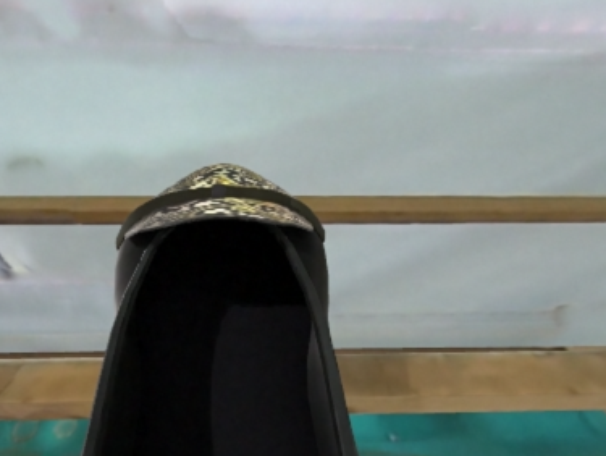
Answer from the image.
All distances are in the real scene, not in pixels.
1. What is the direct line distance between the spot at [577, 375] and the spot at [136, 306]? Answer in a sentence.
Taking depth into account, the spot at [577, 375] and the spot at [136, 306] are 27 centimetres apart.
2. Let me know the depth of the spot at [233, 246]. Answer in a sentence.
The estimated depth of the spot at [233, 246] from the camera is 17 centimetres.
3. Not the pixel distance, the real one: how far is the spot at [233, 246] from the spot at [343, 219]? Answer in a sentence.
The straight-line distance between the spot at [233, 246] and the spot at [343, 219] is 22 centimetres.
